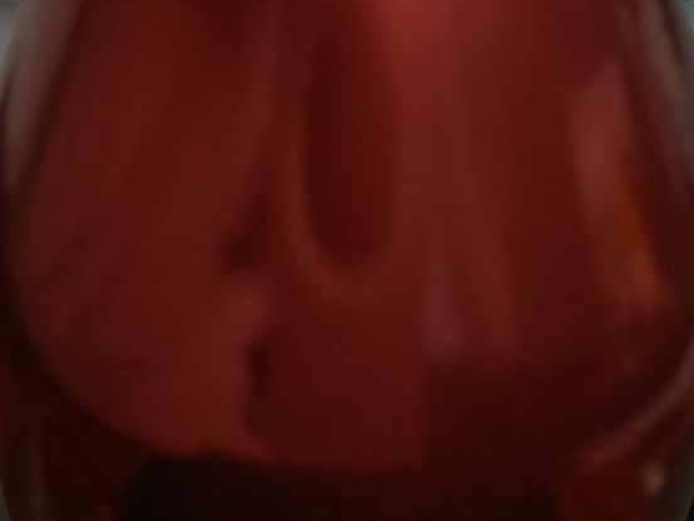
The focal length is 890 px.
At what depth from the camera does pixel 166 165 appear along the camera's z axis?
0.038m

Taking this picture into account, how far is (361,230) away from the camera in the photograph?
0.037 meters

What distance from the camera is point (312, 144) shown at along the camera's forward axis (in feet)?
0.119

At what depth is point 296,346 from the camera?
0.037m

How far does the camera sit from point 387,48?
0.036 metres

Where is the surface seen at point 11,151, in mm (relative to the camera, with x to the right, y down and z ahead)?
(-17, -5, 43)

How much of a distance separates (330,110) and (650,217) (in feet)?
0.052

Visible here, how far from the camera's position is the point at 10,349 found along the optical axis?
4.3 cm

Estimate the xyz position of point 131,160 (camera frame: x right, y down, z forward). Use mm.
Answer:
(-9, -4, 38)

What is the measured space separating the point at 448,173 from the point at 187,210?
0.011 metres

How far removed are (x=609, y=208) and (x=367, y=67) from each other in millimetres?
13

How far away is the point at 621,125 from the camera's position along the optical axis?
0.131 feet

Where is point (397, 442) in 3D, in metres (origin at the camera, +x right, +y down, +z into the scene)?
(0.002, 0.008, 0.038)

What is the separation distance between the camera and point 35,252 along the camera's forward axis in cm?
4.1

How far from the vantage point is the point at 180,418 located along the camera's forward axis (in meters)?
0.039

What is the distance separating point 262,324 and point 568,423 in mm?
14
